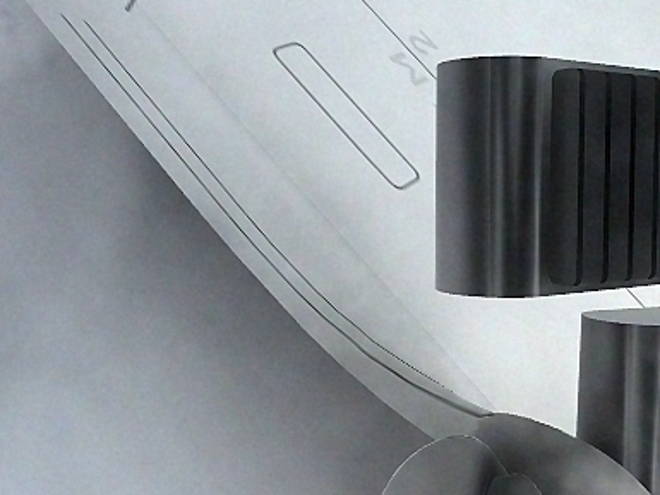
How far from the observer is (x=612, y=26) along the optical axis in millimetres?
251

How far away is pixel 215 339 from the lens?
15.9 centimetres

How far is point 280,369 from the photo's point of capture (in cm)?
16.1

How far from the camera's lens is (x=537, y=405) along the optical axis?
0.518 feet

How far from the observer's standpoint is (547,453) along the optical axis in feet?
0.305

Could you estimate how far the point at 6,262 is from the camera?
0.151 metres

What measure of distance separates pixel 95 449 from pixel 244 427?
0.087 ft

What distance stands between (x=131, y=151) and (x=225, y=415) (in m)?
0.058

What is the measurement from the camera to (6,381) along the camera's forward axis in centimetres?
14.2

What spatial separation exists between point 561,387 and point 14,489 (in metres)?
0.102

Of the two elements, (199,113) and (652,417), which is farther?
(199,113)

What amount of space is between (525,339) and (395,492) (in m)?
0.086

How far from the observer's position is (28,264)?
0.501 ft

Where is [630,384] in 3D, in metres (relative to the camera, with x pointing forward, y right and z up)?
(0.098, 0.036, -0.016)

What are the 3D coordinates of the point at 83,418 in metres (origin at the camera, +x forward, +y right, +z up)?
(0.144, -0.042, -0.029)

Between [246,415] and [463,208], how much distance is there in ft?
0.289

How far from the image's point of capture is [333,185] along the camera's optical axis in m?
0.165

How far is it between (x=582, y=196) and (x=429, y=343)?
0.076 metres

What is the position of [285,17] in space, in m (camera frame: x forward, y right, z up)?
(0.191, -0.010, 0.053)
